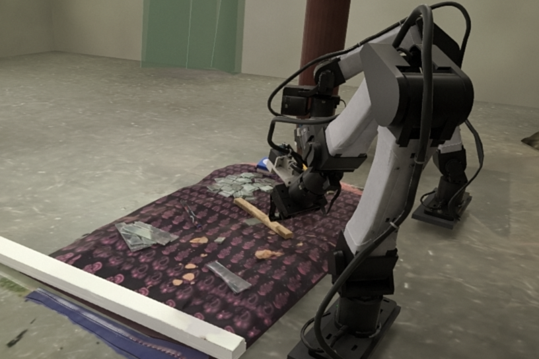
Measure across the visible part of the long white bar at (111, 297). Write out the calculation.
True span: about 4.4 cm
Opposite edges: (107, 309), (117, 285)
Apparent span = sqrt((117 - 107)^2 + (309 - 285)^2) = 26 px
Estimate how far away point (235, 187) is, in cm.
127.9
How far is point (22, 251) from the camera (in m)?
0.941
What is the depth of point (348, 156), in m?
0.762
